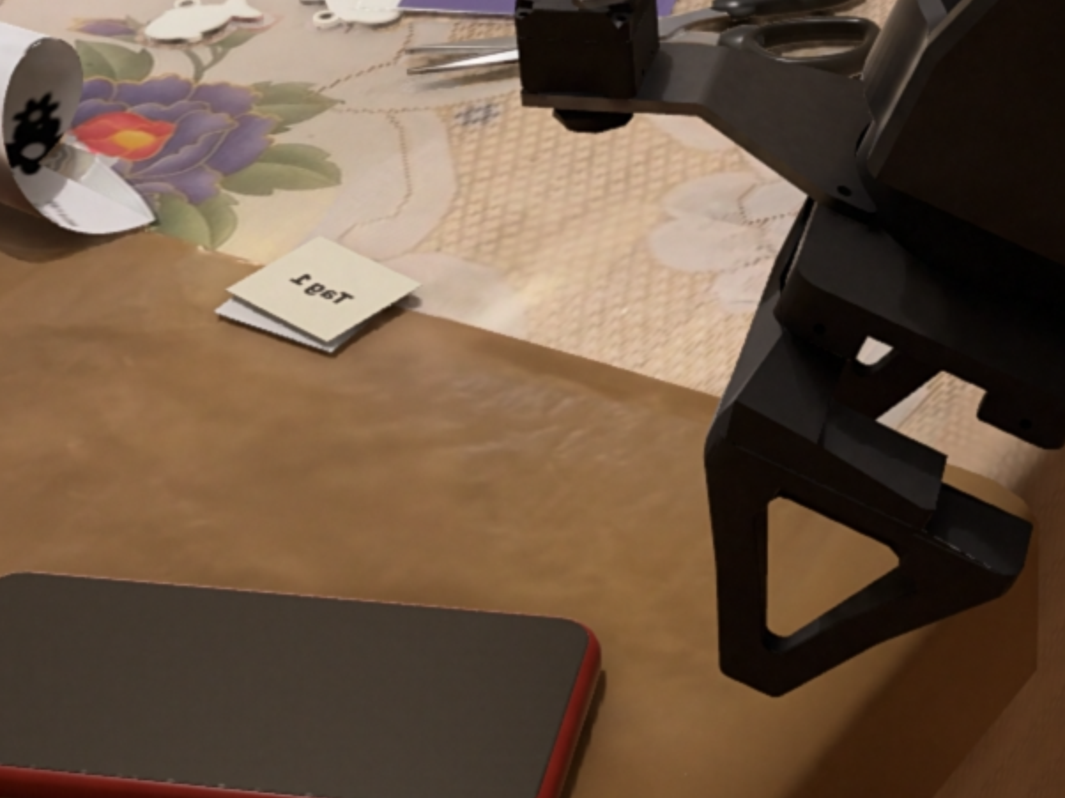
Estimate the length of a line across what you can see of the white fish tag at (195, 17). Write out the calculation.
Real size ≈ 3.8 cm
Edges: (145, 34), (245, 1)
Size in the image = √((245 − 145)² + (34 − 1)²) = 105 px
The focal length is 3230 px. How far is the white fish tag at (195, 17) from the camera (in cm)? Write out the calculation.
Distance = focal length × real size / size in the image = 3230 × 3.8 / 105 = 116.9 cm
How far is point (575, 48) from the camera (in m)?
0.669
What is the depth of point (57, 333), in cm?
96.0
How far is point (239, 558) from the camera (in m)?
0.858
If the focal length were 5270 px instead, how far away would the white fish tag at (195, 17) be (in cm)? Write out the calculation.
Distance = focal length × real size / size in the image = 5270 × 3.8 / 105 = 190.7 cm
